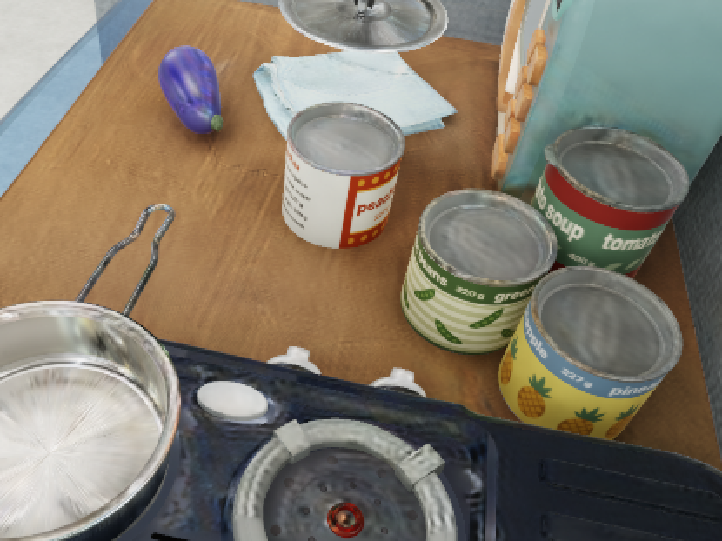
The silver pan at (x=32, y=406) — depth? (in cm) Round it. Number only.
26
What depth would a depth sensor at the camera report for the purple eggplant at (x=181, y=75)? (in cm) Round it. Number only.
47
How far does the camera sit from the yellow pineapple can at (x=597, y=400)? (in cm) Round it. Number only.
32
